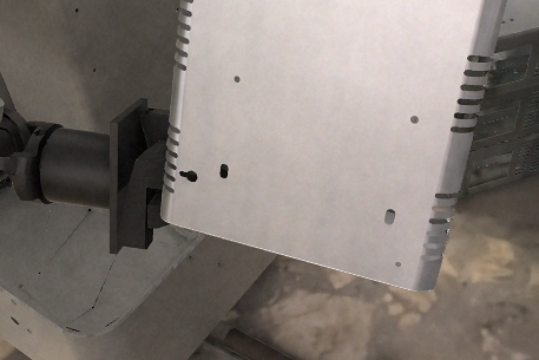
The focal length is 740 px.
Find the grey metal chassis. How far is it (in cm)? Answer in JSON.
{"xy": [313, 177], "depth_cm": 44.7}
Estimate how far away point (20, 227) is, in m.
0.936
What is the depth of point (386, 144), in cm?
42.7
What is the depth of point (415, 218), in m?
0.436
